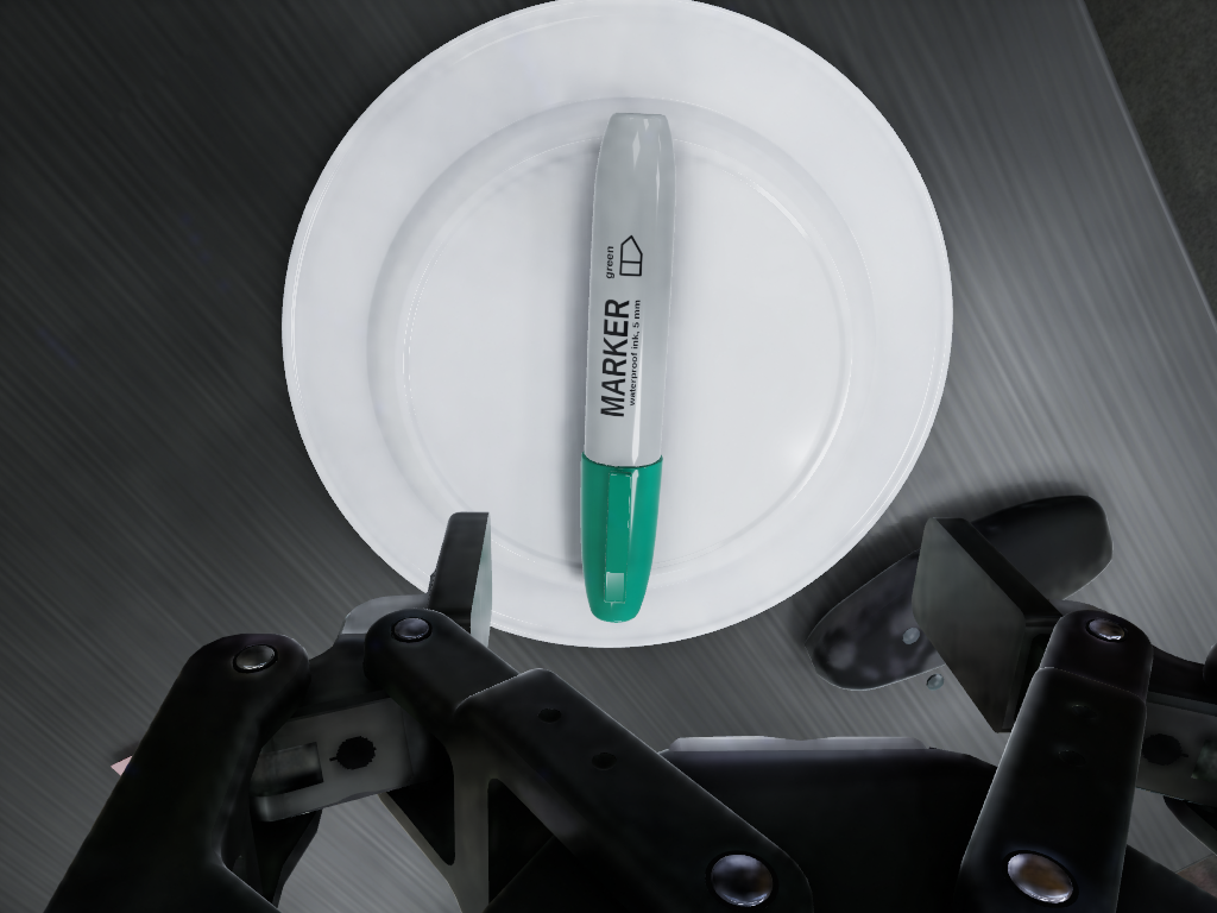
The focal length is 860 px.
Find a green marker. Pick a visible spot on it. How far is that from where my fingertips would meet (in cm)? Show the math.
Where the fingertips would meet: at (695, 529), depth ≈ 17.2 cm
Green marker: at (622, 176), depth ≈ 19.8 cm
Forward = object depth - fingertip depth = 19.8 - 17.2 = 2.6 cm
Right of the fingertips ≈ -1.4 cm
Down from the fingertips ≈ -7.9 cm
Total distance = sqrt(forward^2 + right^2 + down^2) = sqrt(2.6^2 + (-1.4)^2 + (-7.9)^2) = 8.4 cm
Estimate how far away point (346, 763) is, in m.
0.11
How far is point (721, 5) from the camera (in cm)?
21.2
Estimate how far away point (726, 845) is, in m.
0.07
